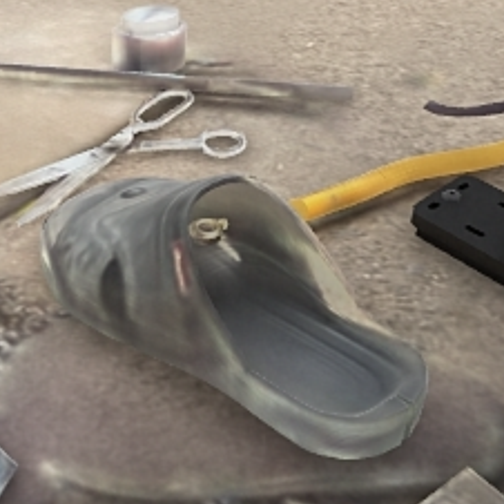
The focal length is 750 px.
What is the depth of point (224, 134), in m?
0.614
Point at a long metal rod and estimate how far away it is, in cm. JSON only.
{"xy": [54, 74], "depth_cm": 67.9}
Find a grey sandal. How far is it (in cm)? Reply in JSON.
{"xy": [275, 353], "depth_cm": 39.0}
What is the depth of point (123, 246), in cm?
40.2
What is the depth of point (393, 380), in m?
0.375
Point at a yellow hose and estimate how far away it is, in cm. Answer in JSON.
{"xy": [404, 170], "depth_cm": 55.3}
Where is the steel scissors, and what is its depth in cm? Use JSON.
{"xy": [81, 170], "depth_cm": 56.8}
